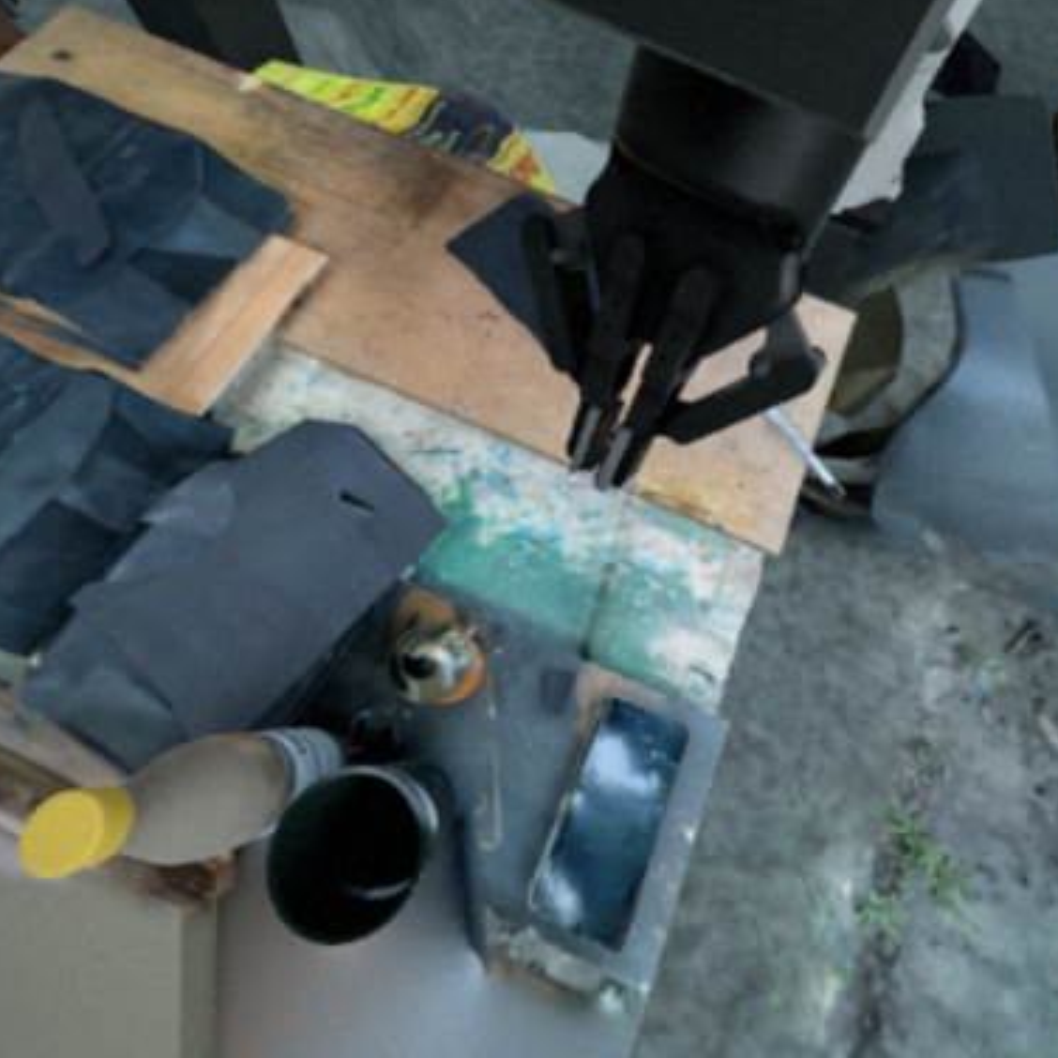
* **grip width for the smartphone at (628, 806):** 77 mm
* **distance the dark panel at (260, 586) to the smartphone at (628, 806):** 345 mm
